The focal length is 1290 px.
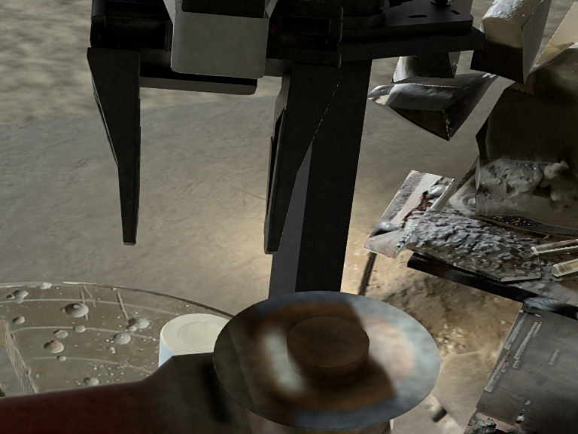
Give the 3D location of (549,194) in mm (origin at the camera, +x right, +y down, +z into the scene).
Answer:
(223, -20, 1108)

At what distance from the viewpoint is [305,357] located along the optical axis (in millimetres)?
448

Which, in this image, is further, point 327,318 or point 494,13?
point 494,13

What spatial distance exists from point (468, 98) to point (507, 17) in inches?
3.95

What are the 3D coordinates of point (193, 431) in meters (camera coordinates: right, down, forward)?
(-0.032, 0.073, 0.438)

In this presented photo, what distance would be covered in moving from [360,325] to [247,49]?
110 mm

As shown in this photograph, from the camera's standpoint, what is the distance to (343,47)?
2.969ft

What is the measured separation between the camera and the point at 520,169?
1122 mm

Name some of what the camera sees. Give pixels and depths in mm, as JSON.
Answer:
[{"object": "metal rod", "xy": [556, 267], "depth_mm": 1047}]

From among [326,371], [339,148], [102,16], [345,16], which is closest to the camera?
[326,371]

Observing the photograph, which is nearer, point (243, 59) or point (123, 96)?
point (243, 59)

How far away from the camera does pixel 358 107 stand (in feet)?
3.150

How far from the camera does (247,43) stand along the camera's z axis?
0.447m

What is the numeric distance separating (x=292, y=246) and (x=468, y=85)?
10.11 inches

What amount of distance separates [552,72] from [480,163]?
0.381ft

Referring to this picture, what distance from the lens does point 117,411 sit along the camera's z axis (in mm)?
450

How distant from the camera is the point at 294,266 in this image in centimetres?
101.0

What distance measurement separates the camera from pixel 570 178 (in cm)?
111.0
